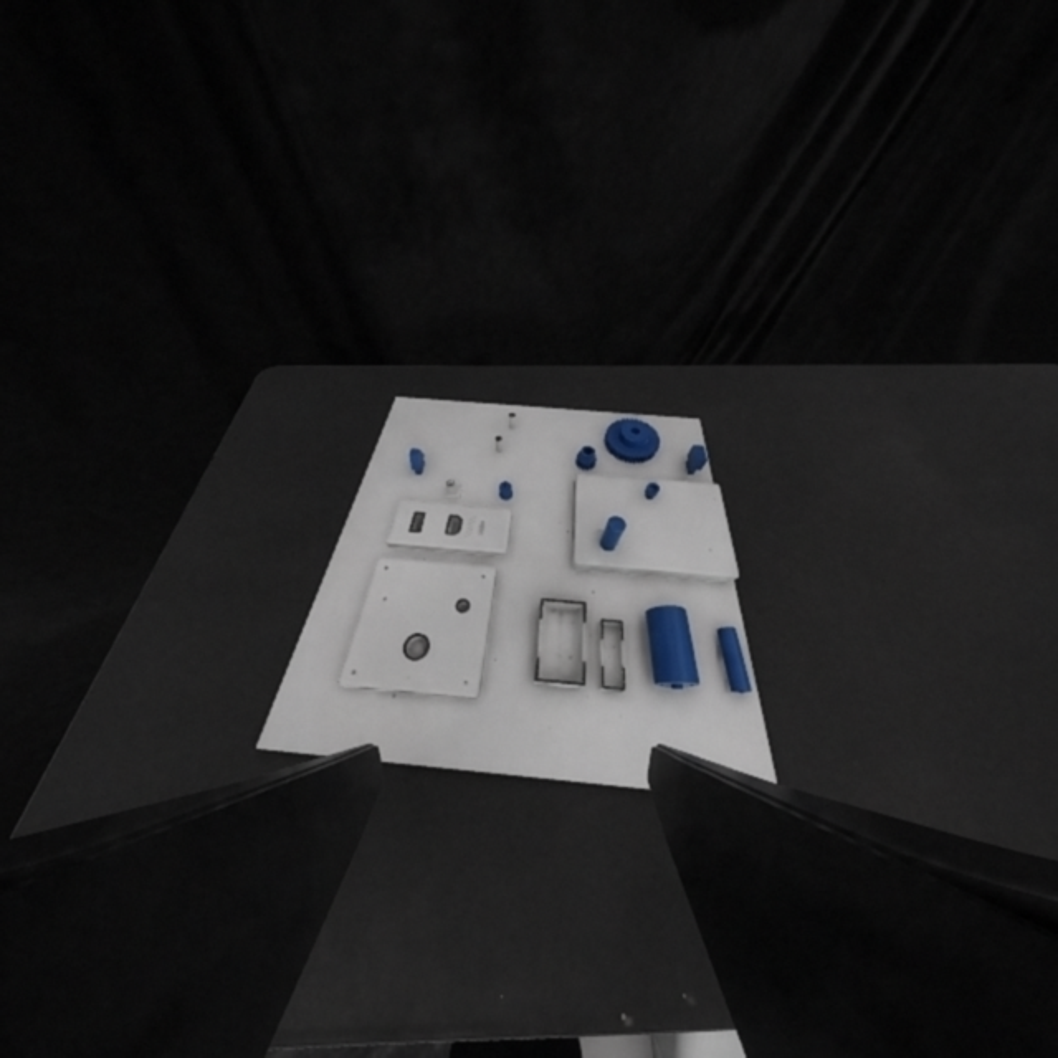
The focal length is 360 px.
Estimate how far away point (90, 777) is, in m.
0.259
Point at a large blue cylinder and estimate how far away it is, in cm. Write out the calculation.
Location: (681, 663)
Endpoints: (666, 605), (677, 689)
Size in pixels = √((677 - 666)² + (689 - 605)²) = 85 px
Physical size ≈ 6.3 cm
Depth = focal length × physical size / size in pixels = 360 × 6.3 / 85 = 26.7 cm
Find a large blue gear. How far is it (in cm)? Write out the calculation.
Location: (625, 440)
Endpoints: (606, 432), (657, 449)
Size in pixels = √((657 - 606)² + (449 - 432)²) = 54 px
Physical size ≈ 6.1 cm
Depth = focal length × physical size / size in pixels = 360 × 6.1 / 54 = 40.7 cm
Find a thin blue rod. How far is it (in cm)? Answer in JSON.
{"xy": [733, 671], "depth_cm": 28.4}
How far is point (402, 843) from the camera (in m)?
0.243
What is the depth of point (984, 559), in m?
0.358
